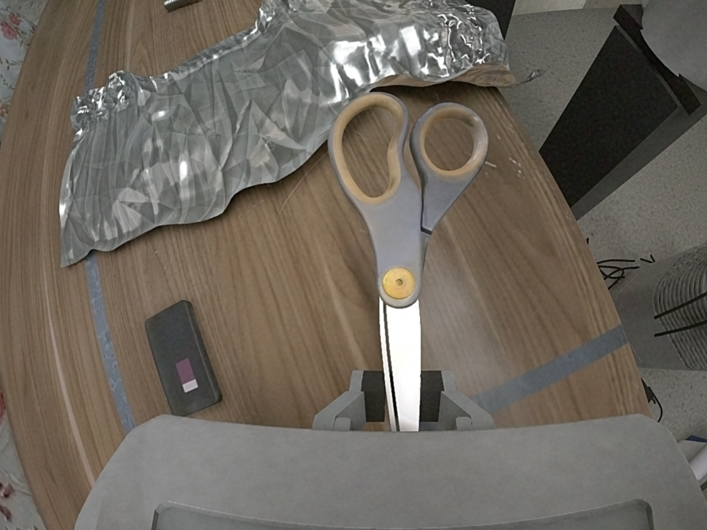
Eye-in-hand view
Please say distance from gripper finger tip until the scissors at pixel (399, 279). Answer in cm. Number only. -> 5
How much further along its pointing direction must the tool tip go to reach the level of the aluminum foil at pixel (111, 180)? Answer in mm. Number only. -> 205
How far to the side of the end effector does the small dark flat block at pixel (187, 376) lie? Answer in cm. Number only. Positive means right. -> -18
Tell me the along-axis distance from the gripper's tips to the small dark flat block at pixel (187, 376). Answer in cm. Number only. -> 9
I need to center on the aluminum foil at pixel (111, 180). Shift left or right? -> left
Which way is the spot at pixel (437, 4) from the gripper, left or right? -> right
